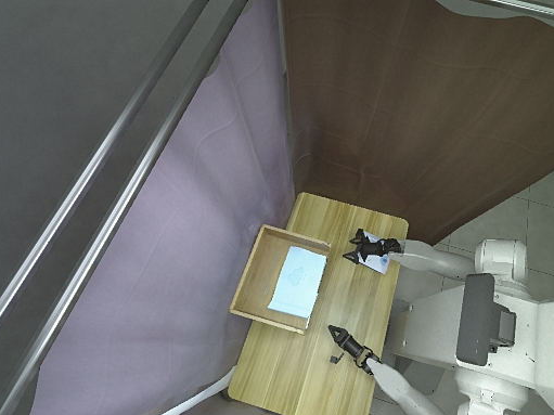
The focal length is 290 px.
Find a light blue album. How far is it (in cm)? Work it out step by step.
Pixel: (295, 268)
Opposite edges: (288, 312), (308, 251)
Size in pixels = √((308 - 288)² + (312 - 251)²) = 64 px
Physical size ≈ 23.8 cm
Distance from the camera = focal length · physical size / size in pixels = 290 · 23.8 / 64 = 107.8 cm
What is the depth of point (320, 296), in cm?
139.6
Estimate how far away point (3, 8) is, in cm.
71.6
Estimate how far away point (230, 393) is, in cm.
124.7
